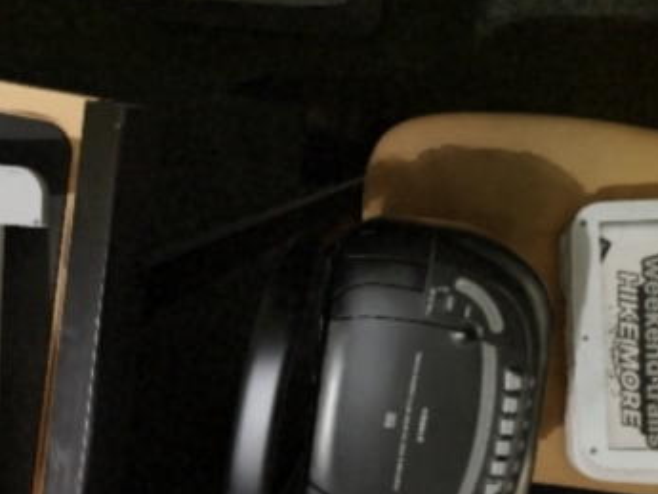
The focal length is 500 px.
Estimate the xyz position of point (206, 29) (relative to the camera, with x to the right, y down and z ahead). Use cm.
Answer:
(-21.6, -42.3, 98.6)

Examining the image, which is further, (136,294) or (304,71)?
(304,71)

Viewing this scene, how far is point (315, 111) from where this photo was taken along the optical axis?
3.157 ft

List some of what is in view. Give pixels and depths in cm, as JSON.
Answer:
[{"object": "black cd radio", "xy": [454, 384], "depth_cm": 36.4}]

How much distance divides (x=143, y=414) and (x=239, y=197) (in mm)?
492

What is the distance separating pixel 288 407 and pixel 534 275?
83.8cm

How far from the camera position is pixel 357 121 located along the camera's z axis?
94.4 cm

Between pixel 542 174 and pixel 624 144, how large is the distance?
0.087 meters

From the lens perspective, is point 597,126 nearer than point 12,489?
No

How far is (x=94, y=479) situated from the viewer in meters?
0.303

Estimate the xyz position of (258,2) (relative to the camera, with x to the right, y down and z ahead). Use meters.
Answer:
(-0.091, -0.350, 0.708)

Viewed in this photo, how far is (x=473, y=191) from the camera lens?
18.75 inches

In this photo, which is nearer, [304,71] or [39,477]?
[39,477]

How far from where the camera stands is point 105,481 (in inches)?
12.35

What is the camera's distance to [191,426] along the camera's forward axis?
3.848ft

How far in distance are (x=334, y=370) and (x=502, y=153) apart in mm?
254

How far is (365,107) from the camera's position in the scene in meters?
0.934

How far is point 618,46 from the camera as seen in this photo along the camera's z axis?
776mm
